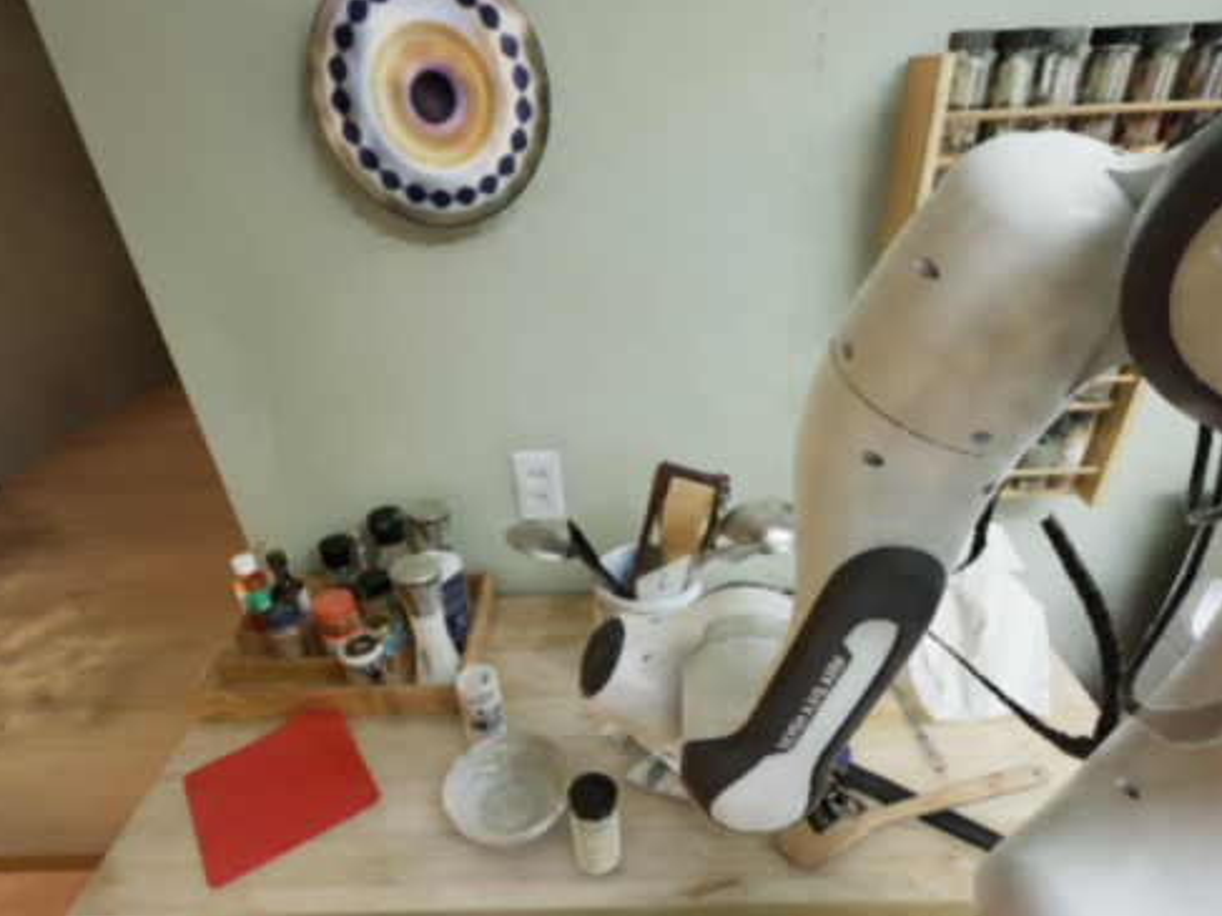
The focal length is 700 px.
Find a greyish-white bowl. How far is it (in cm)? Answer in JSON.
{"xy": [478, 799], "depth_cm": 81.5}
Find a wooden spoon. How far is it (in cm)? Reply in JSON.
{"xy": [809, 846], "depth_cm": 75.2}
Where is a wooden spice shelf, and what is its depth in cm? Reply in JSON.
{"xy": [919, 134], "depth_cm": 73.8}
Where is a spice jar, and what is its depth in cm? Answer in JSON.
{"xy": [1112, 51], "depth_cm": 69.6}
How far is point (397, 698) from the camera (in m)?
0.93
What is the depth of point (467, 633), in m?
1.02
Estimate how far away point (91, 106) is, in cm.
78.8
